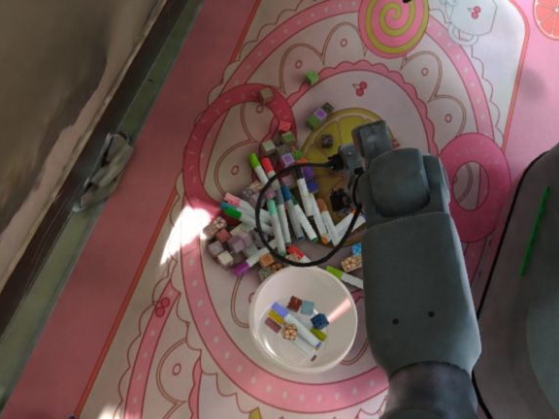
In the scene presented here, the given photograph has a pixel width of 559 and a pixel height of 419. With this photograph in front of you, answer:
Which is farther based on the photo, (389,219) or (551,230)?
(551,230)

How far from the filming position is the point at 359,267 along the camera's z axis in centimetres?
112.6

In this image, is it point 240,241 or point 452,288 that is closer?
point 452,288

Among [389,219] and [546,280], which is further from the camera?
[546,280]

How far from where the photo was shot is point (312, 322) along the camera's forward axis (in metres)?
1.06

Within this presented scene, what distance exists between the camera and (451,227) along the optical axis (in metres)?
0.63

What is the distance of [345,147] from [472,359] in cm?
40.9

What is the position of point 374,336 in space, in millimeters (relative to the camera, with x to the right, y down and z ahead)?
(86, 115, 574)

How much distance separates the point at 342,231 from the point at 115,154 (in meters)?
0.43

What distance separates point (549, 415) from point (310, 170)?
0.56 metres

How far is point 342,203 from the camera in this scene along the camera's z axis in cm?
89.9

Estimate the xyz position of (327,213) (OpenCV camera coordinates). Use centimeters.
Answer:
(8.7, 0.8, 113.7)

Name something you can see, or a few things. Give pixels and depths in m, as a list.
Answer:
- white bucket (287, 282): 1.024 m
- lavender-capped marker (316, 342): 1.047 m
- crumpled grey-green scrap (123, 151): 1.125 m
- blue-capped marker (300, 232): 1.122 m
- black capped marker (301, 180): 1.142 m

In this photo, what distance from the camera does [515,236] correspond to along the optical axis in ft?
3.41

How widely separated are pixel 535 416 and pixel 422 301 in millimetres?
420

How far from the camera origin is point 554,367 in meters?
0.85

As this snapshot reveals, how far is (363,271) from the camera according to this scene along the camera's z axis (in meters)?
0.63

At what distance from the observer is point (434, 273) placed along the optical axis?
587mm
